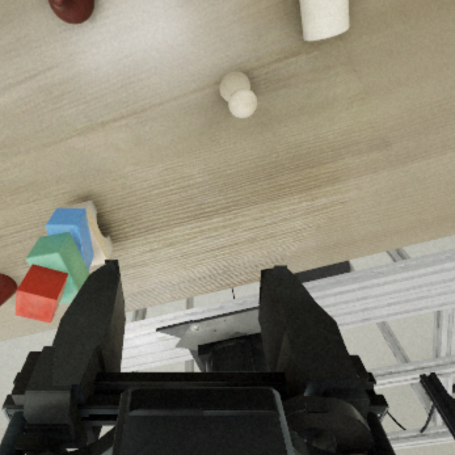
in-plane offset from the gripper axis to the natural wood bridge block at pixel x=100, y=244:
Left: 87 mm; down: 116 mm.
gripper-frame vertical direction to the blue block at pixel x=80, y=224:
Down.
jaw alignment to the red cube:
Left: 112 mm; down: 101 mm.
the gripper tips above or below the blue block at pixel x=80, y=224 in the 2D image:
Below.
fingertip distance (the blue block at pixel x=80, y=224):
192 mm.
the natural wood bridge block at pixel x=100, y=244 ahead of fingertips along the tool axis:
173 mm.
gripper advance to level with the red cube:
83 mm.
